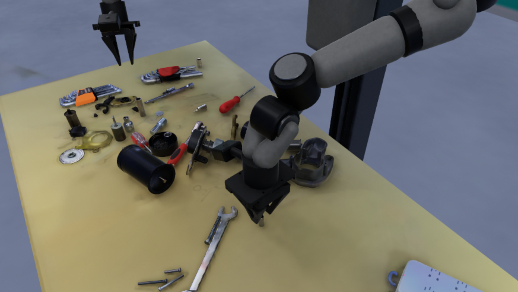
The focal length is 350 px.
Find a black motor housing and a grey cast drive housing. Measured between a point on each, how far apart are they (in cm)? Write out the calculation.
Black motor housing: at (131, 158), depth: about 70.8 cm
Grey cast drive housing: at (316, 156), depth: about 77.4 cm
Gap in the image plane: about 38.1 cm
Depth gap = 77.4 - 70.8 = 6.6 cm
Distance = sqrt(gap in the image plane^2 + depth gap^2) = sqrt(38.1^2 + 6.6^2) = 38.7 cm
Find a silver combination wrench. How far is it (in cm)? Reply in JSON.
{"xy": [200, 272], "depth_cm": 58.6}
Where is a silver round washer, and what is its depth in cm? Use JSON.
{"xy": [69, 159], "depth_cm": 79.2}
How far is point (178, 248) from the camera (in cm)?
62.6
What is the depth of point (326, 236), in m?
0.643
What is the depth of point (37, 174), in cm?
76.1
